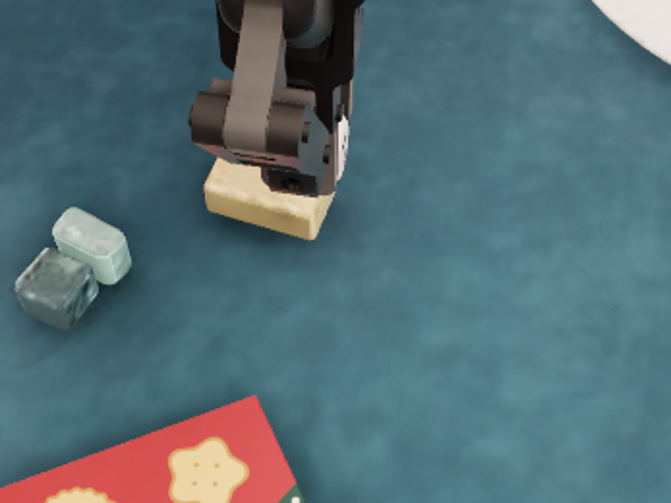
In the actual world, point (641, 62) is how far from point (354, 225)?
13.6 cm
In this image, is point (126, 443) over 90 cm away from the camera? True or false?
false
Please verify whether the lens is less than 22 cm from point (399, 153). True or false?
false
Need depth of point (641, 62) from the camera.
52.7 cm
